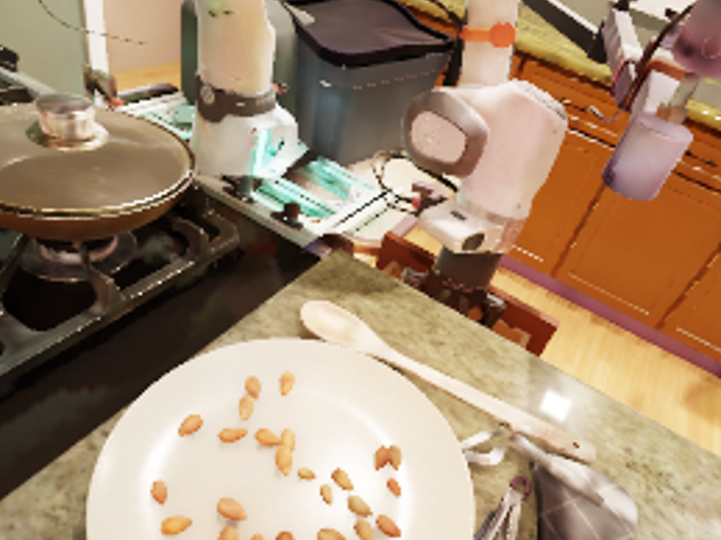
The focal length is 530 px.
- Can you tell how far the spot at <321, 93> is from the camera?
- 37.7in
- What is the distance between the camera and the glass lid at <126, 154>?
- 18.4in
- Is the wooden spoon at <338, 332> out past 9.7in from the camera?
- Yes
